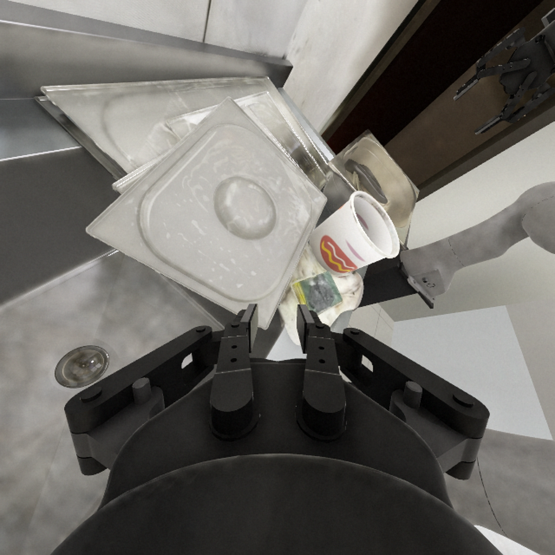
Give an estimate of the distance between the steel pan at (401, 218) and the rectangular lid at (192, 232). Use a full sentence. The estimated distance from the rectangular lid at (192, 232) to the steel pan at (401, 218) is 22.1 inches.
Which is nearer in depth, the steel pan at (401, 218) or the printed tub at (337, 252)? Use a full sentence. Between the printed tub at (337, 252) and the steel pan at (401, 218), the nearer to the camera turns out to be the printed tub.
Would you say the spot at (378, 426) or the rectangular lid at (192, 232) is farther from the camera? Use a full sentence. Of the pair the spot at (378, 426) and the rectangular lid at (192, 232), the one farther out is the rectangular lid at (192, 232).
